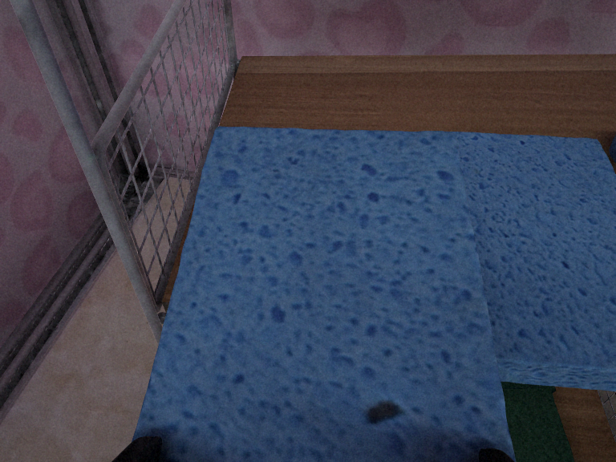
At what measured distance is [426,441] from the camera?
0.09 m

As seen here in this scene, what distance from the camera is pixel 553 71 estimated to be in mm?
279

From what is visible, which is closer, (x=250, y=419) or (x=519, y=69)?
(x=250, y=419)

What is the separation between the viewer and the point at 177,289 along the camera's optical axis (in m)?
0.11

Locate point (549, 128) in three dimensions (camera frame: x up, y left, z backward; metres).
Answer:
(0.052, -0.122, -0.242)

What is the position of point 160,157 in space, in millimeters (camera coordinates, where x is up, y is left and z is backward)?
(28, 56, -183)

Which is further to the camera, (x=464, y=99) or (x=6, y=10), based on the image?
(x=6, y=10)

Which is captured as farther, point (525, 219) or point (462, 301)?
point (525, 219)

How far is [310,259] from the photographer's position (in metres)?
0.12

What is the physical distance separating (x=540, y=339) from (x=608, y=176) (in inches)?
3.63

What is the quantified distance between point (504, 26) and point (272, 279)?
398 millimetres

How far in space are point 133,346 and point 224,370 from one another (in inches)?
14.89

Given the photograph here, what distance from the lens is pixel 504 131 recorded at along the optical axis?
24.2 centimetres

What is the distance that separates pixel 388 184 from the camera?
132 mm

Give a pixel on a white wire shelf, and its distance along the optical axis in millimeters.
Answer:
(54, 80), 109 millimeters

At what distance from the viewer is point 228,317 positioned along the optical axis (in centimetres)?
10.9

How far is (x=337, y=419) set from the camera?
3.74 inches

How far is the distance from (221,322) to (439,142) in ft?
0.27
